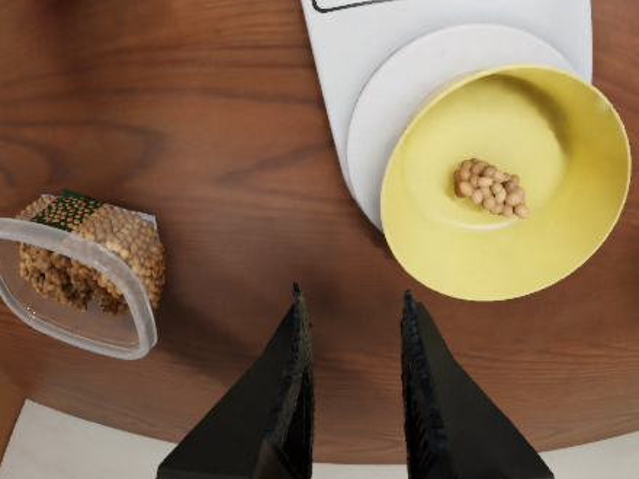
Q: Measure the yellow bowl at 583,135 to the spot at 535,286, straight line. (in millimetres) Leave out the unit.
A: 82
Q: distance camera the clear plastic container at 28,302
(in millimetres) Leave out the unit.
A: 264
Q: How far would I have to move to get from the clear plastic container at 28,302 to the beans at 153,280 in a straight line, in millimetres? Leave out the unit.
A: 140
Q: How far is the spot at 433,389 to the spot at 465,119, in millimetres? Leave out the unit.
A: 135
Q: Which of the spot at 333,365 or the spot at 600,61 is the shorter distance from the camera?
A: spot at 600,61
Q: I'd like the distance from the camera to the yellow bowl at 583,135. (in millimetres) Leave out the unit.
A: 146
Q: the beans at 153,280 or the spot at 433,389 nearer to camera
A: spot at 433,389
